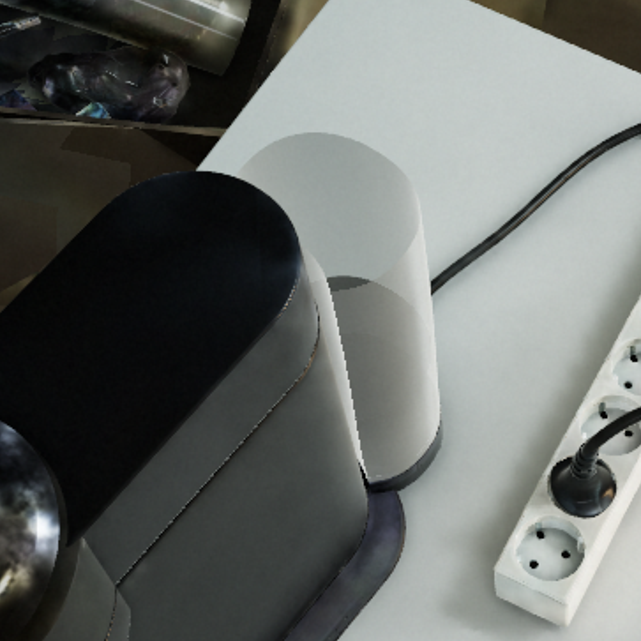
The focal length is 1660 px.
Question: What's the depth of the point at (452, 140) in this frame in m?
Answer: 1.111 m

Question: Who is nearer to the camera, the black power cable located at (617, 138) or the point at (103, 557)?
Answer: the point at (103, 557)

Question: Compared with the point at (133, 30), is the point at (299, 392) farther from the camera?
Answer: no

